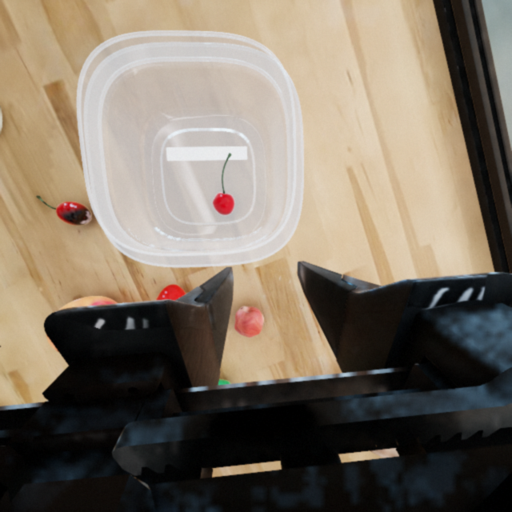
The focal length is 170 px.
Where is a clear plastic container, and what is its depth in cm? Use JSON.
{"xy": [166, 122], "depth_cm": 17.5}
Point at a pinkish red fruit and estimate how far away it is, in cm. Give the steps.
Pixel: (254, 319)
Opposite edges: (247, 336), (250, 306)
Size in the image = sqrt((250 - 247)^2 + (336 - 306)^2) = 30 px
Real size ≈ 3.0 cm
Depth = focal length * real size / size in the image = 170 * 3.0 / 30 = 17.0 cm
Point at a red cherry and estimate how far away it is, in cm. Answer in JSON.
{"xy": [226, 206], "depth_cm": 16.5}
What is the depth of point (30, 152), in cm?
17.4
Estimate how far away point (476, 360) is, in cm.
3.2
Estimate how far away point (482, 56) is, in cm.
16.9
